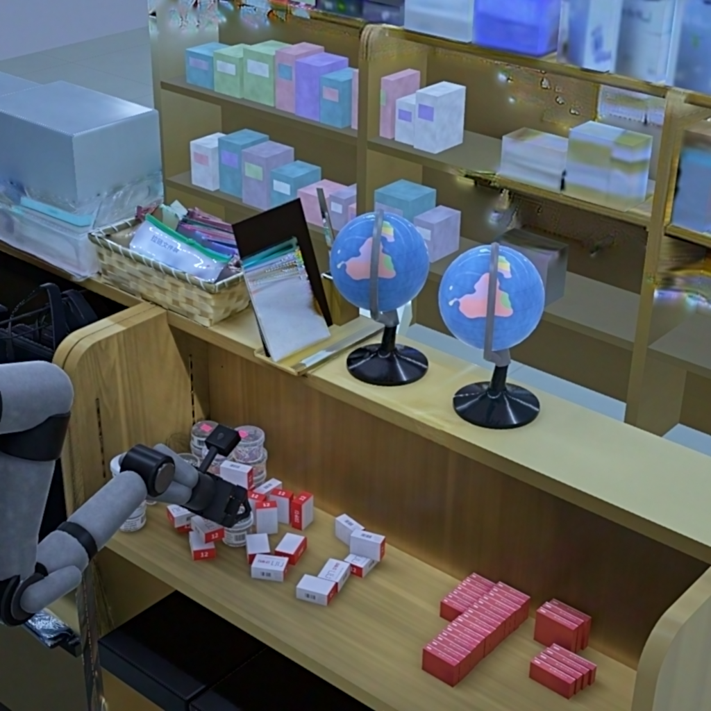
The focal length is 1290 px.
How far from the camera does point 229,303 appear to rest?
6.809 ft

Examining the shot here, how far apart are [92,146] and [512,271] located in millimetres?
802

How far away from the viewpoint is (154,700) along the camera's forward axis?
219.1 centimetres

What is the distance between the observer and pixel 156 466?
6.018 feet

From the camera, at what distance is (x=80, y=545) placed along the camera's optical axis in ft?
5.685

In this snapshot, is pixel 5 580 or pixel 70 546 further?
pixel 70 546

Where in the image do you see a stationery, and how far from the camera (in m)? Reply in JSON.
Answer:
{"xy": [286, 277], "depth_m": 1.983}

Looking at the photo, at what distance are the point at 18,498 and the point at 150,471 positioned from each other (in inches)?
10.92

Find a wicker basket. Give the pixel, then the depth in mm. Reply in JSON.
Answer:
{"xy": [118, 268], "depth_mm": 2175}

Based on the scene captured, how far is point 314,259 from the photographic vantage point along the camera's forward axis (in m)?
2.040

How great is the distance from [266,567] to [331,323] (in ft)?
1.307

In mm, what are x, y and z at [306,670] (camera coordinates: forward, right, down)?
(2191, -83, 534)

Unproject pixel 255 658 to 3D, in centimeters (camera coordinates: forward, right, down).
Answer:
(221.5, -17.1, 52.0)

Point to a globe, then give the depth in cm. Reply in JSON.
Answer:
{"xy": [389, 255], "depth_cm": 183.7}

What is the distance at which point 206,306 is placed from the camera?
205.6cm

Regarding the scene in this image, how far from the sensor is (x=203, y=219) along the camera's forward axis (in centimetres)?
224.3

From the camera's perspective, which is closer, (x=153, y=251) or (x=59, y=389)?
(x=59, y=389)

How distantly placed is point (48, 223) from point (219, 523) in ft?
2.069

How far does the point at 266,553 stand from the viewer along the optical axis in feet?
6.727

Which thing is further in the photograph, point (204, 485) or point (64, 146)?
point (64, 146)
